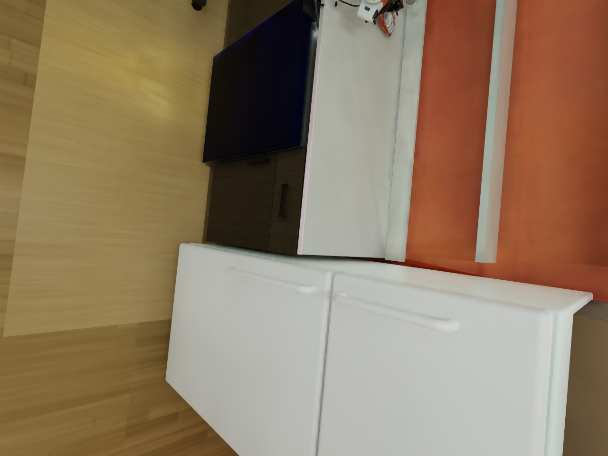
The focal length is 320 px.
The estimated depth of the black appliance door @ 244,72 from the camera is 4.9 ft.
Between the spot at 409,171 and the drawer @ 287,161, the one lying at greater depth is the spot at 409,171.
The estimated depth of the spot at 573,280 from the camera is 3.6 ft.
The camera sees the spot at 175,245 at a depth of 5.7 ft.
